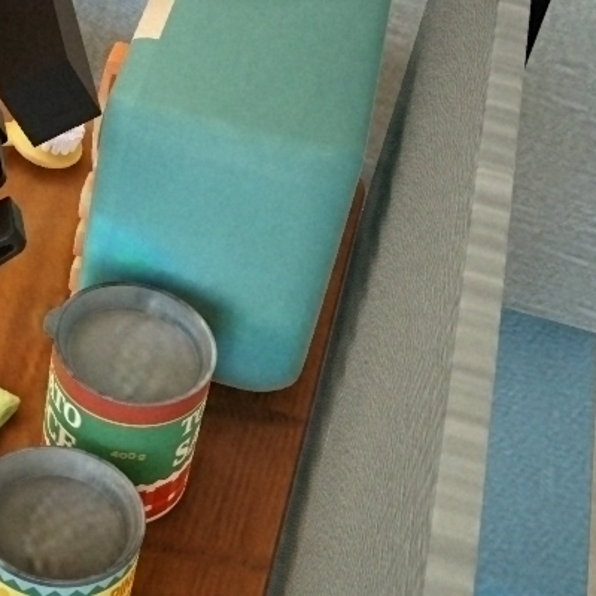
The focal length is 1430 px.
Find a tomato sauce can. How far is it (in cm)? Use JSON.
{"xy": [103, 389], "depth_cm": 57.4}
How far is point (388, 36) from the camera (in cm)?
96.2
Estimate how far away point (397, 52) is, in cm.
96.8
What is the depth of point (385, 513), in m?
0.31
